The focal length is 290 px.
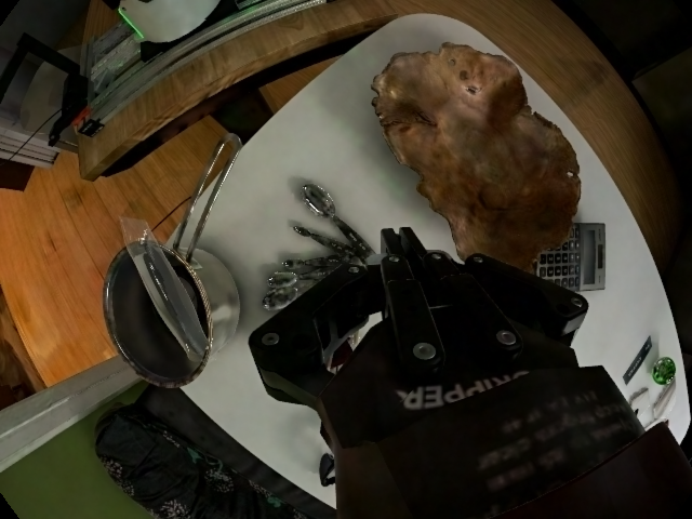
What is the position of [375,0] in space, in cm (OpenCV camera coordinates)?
(4.7, -41.0, 32.3)

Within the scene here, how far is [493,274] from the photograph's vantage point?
0.11 metres

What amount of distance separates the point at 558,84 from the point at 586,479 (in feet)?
5.69

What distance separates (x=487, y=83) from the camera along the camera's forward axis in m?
0.30

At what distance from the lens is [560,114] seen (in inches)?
13.06

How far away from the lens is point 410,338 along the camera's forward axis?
0.244 ft

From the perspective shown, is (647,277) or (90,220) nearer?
(647,277)

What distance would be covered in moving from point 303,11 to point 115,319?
0.52 meters

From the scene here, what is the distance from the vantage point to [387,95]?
0.30 metres

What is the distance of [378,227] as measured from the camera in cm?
35.3

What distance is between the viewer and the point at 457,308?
3.56 inches

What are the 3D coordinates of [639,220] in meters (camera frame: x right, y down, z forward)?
(1.679, -0.226, 1.016)

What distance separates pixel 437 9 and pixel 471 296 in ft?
5.37

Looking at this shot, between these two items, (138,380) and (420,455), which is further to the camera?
(138,380)

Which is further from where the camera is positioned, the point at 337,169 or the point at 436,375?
the point at 337,169

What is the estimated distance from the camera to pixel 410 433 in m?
0.04

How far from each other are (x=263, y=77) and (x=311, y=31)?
114 mm
